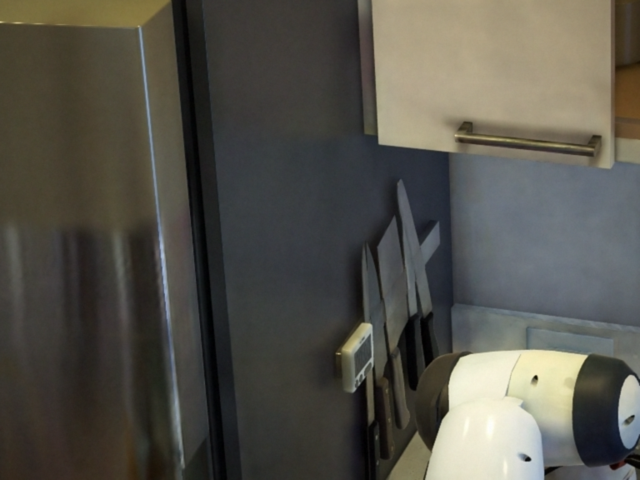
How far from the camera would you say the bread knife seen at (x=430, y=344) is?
312 centimeters
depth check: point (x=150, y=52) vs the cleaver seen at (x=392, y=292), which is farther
The cleaver seen at (x=392, y=292)
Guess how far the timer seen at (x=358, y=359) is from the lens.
283 centimeters
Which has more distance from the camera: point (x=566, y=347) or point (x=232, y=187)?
Point (x=566, y=347)
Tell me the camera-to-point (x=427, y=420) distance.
216 centimeters
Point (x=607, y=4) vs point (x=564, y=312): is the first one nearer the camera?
Yes
